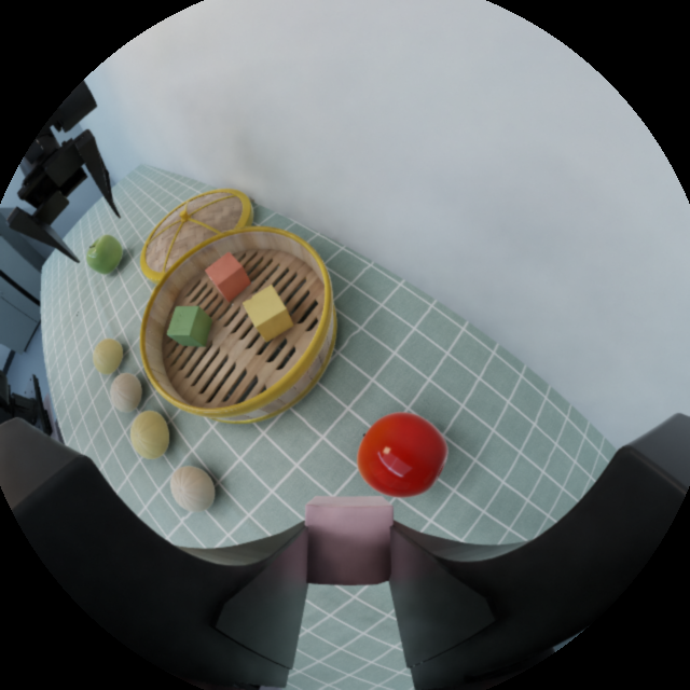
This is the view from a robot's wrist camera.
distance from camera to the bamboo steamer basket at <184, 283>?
0.284 m

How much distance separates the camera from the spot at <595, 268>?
0.122 m

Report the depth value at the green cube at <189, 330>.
0.223 m

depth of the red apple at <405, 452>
0.165 m

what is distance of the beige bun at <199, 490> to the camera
0.193 m

